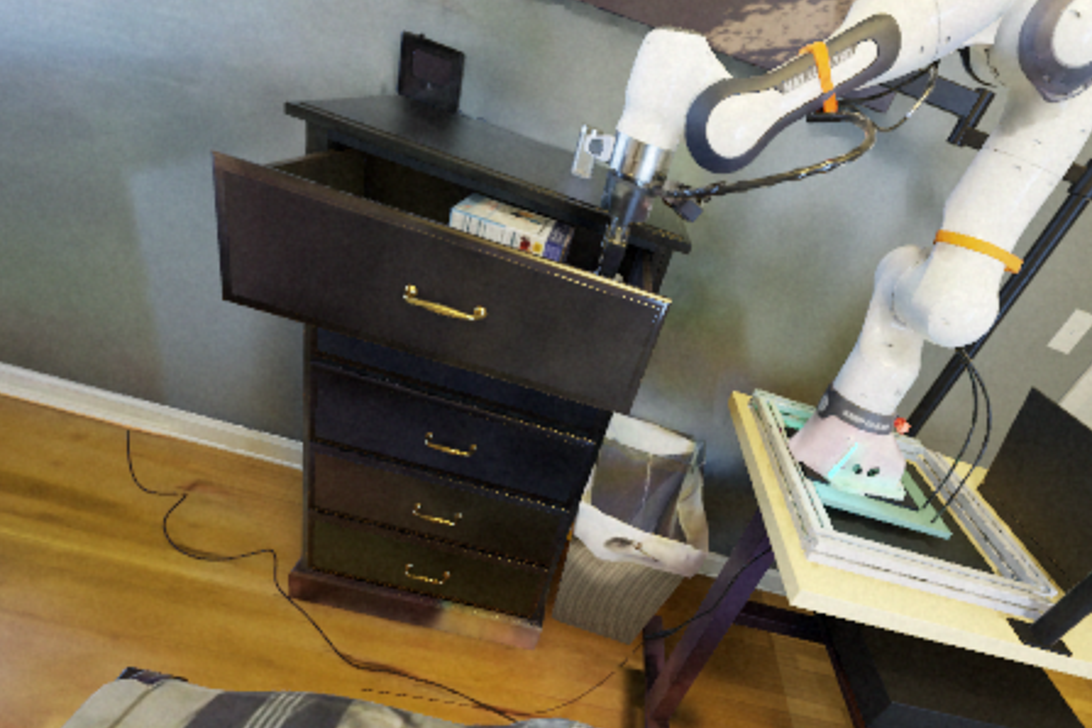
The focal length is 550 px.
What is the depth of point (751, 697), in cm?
169.3
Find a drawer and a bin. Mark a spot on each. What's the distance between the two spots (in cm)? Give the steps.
Drawer: at (374, 404), depth ≈ 115.0 cm
Bin: at (631, 531), depth ≈ 137.7 cm
Offset in the image plane ≈ 61.3 cm
Depth offset = 137.7 - 115.0 = 22.7 cm
Total distance = √(offset in the image plane² + depth offset²) = √(61.3² + 22.7²) = 65.4 cm
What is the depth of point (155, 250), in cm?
148.5
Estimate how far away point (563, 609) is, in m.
1.65
